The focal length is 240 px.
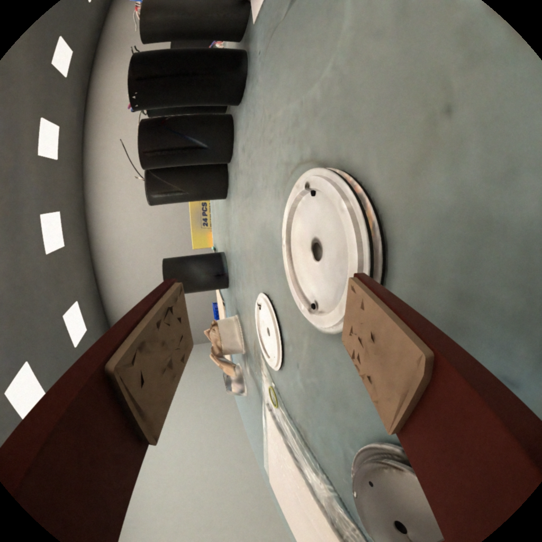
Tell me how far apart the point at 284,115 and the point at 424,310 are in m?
0.17

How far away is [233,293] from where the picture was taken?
0.53m

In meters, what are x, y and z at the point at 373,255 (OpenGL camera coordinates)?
(0.043, 0.006, -0.092)

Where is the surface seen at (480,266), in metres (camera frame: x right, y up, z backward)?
(0.061, 0.001, -0.050)

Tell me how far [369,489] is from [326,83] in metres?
0.23

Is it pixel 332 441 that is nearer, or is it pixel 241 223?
pixel 332 441

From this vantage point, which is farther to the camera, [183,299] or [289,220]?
[289,220]

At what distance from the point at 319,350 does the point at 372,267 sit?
89 mm

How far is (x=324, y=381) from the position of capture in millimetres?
153

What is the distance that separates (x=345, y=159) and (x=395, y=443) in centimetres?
14.4

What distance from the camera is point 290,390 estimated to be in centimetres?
22.5

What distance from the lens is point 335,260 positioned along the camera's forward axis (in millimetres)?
114

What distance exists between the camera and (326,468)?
154 millimetres

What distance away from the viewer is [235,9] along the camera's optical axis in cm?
18.2

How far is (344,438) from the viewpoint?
0.421 feet

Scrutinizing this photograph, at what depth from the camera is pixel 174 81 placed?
8.51 inches

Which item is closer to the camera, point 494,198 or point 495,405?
point 495,405

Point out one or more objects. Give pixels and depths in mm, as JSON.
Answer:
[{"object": "flat white rectangular sheet", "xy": [304, 512], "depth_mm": 203}, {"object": "beige cloth", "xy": [214, 331], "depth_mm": 450}, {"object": "off-white short cylinder", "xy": [235, 336], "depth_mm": 457}]
